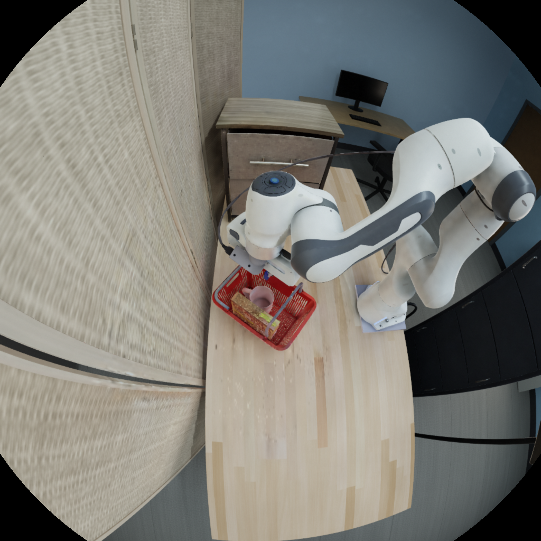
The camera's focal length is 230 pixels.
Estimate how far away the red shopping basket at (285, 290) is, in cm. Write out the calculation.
Physical span: about 27.6 cm
Edge pixels: (230, 273), (303, 326)
Span in the image = sqrt((303 - 230)^2 + (326 - 273)^2) = 90 px
Distance = focal length * physical span / span in the image = 230 * 27.6 / 90 = 70.5 cm
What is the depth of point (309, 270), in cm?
34.6
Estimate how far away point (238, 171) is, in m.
0.744
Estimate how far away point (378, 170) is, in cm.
190.9
